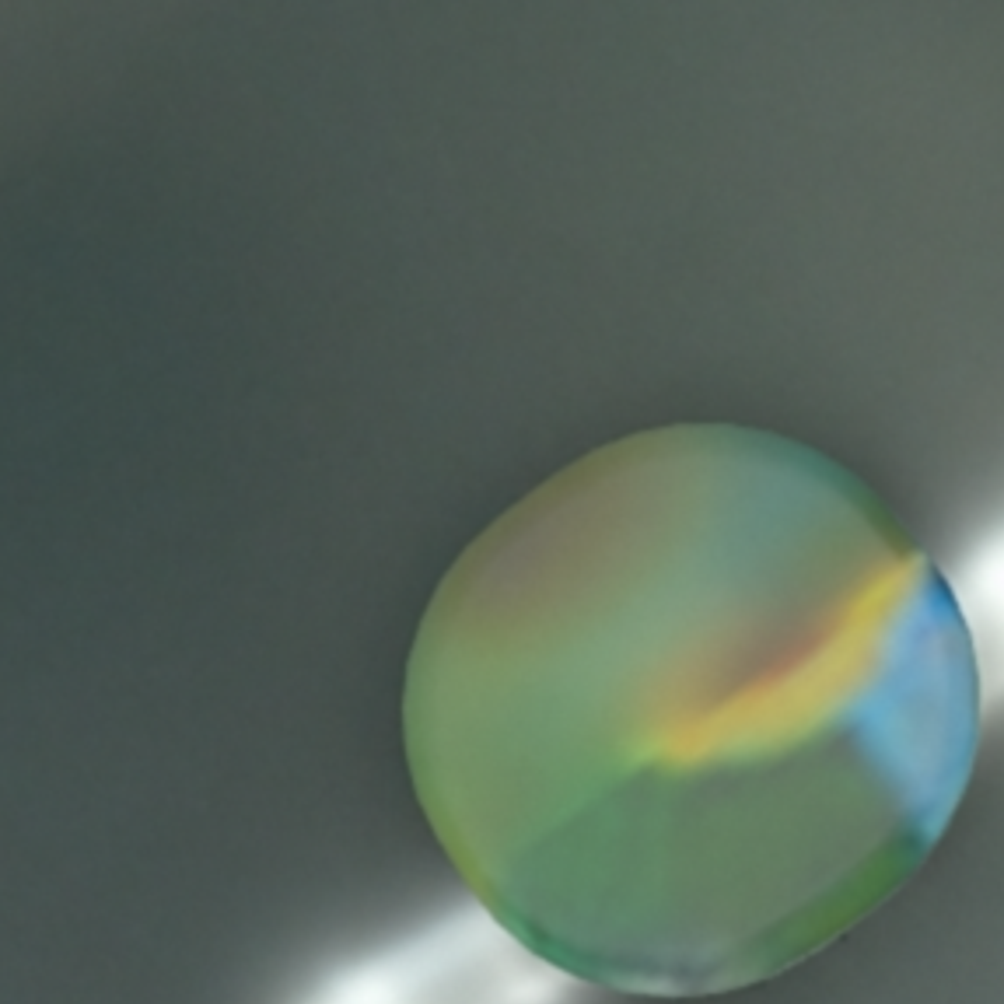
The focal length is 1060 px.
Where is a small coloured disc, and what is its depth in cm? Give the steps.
Position in the image: (788, 659)
Edges: (465, 878), (916, 540)
Size in pixels = √((916 − 465)² + (878 − 540)²) = 564 px
True size ≈ 4.6 cm
Distance = focal length × true size ÷ size in pixels = 1060 × 4.6 ÷ 564 = 8.6 cm
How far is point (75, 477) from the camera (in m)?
0.122
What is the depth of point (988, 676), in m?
0.087
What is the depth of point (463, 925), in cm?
9.2
